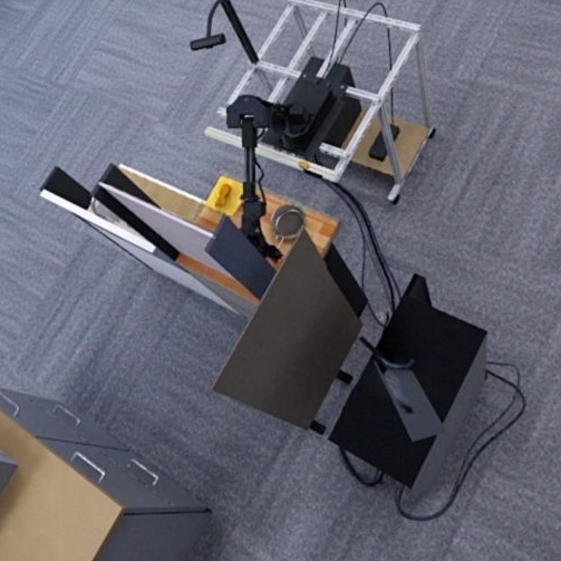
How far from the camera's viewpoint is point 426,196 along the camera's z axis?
219.8 centimetres

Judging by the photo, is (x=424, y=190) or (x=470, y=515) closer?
(x=470, y=515)

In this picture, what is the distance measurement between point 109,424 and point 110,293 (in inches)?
20.69

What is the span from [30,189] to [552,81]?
227.9 cm

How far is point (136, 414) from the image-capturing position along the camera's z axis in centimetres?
225.3

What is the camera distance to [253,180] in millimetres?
1412

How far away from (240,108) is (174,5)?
6.220ft

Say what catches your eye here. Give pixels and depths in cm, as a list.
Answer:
- silver metal vessel [288, 228]: 163.5 cm
- yellow cloth [230, 208]: 170.8 cm

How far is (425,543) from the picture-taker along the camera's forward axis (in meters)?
1.830

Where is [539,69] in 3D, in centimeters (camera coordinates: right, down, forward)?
(97.2, -79.2, 223.3)

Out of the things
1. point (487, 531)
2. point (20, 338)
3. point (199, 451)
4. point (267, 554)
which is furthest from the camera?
point (20, 338)

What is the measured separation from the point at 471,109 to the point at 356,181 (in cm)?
50.8

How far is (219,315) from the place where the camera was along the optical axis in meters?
2.288

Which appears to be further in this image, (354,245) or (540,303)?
(354,245)

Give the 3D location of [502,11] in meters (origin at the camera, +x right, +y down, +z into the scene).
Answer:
(0.886, -1.073, 2.363)

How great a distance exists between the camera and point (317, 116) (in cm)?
166.6

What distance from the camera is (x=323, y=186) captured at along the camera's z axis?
2.339 meters

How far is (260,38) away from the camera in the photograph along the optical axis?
2691 mm
